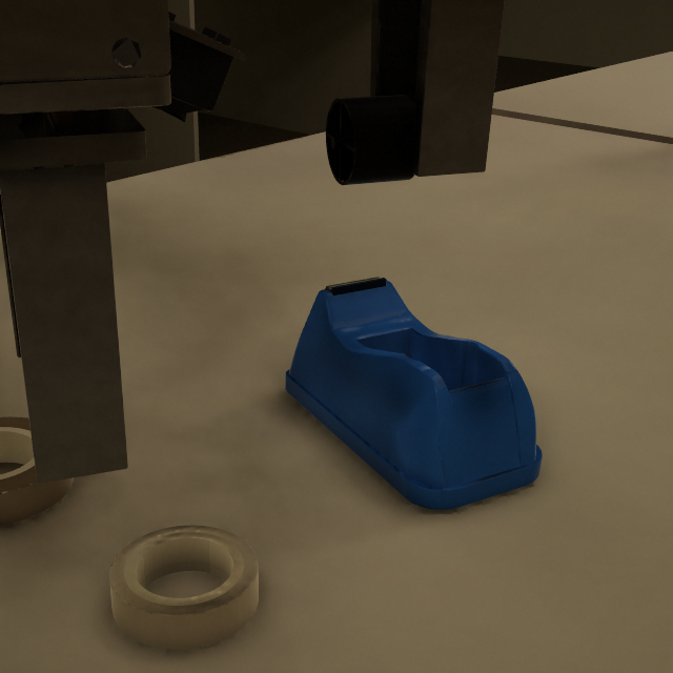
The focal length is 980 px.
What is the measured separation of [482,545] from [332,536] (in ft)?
0.154

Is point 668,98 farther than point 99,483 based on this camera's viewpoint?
Yes

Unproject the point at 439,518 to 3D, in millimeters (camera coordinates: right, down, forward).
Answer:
(33, 60, 320)

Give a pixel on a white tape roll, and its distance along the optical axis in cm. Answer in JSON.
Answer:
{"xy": [206, 550], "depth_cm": 28.8}

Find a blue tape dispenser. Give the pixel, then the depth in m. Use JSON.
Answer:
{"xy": [440, 437], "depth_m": 0.317}

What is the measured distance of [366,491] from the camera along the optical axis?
334 millimetres

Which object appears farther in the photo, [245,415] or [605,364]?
[605,364]

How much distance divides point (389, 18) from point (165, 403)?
0.172 metres

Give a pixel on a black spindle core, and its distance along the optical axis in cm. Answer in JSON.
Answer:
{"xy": [362, 126], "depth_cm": 29.5}

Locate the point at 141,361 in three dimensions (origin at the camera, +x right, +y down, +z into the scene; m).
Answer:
(-0.084, 0.011, 0.425)

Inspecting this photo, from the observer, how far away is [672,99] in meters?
1.056

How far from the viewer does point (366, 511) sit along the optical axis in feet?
1.060

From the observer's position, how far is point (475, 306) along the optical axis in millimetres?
492

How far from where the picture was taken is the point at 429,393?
0.320 metres

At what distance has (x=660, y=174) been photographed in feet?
2.466

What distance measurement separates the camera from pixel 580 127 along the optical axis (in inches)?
36.61

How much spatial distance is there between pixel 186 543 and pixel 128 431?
0.299 ft

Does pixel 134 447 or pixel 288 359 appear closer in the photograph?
pixel 134 447

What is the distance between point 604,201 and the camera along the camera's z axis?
26.65 inches

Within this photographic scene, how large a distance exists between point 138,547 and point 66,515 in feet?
0.152
